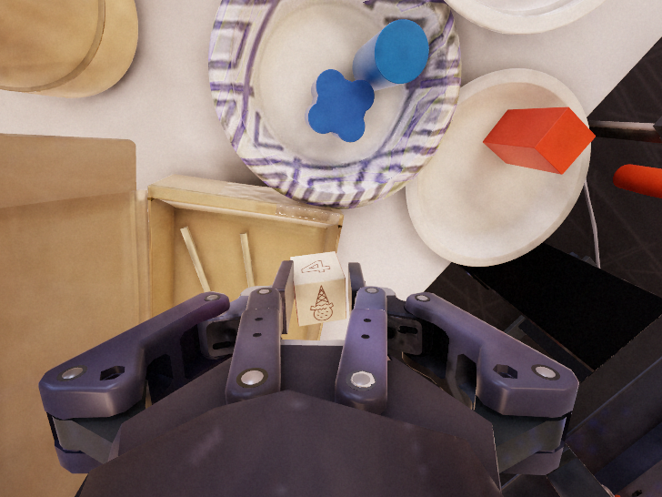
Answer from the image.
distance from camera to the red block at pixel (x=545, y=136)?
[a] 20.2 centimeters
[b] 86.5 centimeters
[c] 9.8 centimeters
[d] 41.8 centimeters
[a] 20.2 centimeters
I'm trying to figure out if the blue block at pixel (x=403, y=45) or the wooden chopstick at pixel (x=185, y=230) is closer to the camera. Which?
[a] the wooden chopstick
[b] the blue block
[b] the blue block
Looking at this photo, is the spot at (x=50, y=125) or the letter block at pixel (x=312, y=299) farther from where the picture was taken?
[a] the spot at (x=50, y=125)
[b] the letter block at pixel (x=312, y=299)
[a] the spot at (x=50, y=125)
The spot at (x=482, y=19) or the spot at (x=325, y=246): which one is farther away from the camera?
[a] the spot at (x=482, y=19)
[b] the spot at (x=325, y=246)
[b] the spot at (x=325, y=246)
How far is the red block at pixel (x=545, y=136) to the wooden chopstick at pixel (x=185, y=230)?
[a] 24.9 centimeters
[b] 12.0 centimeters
[a] 24.9 centimeters
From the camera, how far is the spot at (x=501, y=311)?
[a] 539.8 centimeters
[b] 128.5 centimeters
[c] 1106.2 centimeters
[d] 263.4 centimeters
[b] 128.5 centimeters
